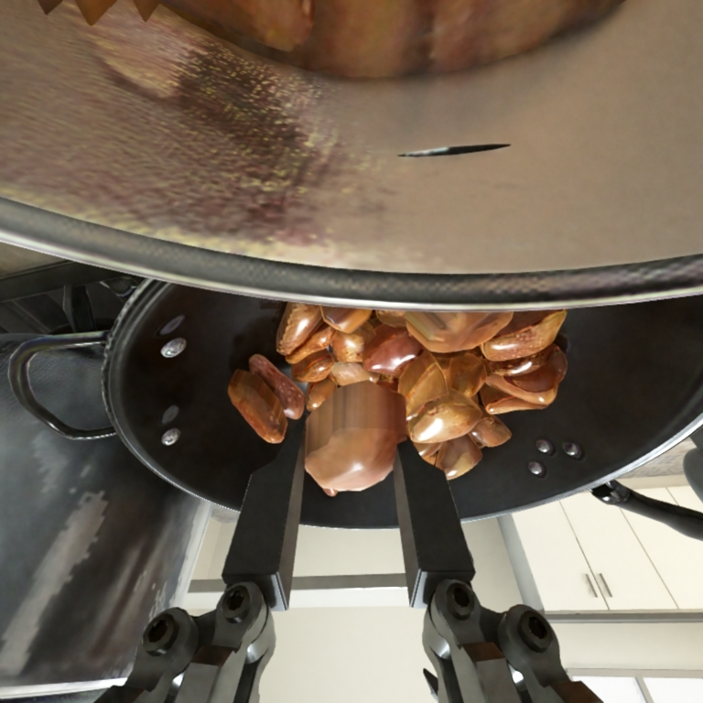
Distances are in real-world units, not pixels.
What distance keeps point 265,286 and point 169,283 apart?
0.223ft

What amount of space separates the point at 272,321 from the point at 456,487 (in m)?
0.25

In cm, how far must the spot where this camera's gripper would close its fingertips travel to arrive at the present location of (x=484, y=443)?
19.6

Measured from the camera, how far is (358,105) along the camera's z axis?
0.09 meters

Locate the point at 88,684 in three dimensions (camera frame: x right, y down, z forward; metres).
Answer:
(-0.141, 0.178, 0.158)

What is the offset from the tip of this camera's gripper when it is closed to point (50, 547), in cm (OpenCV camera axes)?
(-16.5, 8.1, 4.1)

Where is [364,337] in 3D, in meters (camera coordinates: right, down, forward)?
(0.009, -0.010, 0.199)

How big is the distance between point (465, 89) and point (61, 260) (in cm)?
27.2

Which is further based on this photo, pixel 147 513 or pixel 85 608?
pixel 147 513

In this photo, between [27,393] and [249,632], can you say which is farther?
[27,393]

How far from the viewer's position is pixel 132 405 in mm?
152

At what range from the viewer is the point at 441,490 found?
8.2 centimetres

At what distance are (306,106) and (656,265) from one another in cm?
9.1

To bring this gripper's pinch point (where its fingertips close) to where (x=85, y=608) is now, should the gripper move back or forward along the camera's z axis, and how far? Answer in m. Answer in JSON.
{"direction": "forward", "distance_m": 0.042}

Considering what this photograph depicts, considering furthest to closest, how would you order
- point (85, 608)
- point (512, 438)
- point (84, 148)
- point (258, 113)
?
point (512, 438) → point (85, 608) → point (258, 113) → point (84, 148)

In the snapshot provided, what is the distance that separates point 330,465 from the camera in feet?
0.33

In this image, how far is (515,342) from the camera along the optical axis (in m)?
0.20

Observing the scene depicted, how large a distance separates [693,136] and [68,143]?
0.12 meters

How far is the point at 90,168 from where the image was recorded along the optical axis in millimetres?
49

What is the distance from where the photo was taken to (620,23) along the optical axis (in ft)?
0.29

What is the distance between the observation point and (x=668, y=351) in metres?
0.16

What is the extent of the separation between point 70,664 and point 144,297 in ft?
0.67

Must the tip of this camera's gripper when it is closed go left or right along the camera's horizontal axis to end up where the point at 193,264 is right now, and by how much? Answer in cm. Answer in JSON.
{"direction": "left", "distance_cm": 2.4}

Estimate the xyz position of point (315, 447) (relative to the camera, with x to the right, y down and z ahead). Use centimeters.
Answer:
(-1.3, 3.4, 10.4)

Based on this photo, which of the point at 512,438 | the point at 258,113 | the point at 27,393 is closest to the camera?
the point at 258,113

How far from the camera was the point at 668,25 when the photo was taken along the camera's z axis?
3.11 inches

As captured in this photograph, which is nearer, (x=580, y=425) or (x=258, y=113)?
(x=258, y=113)
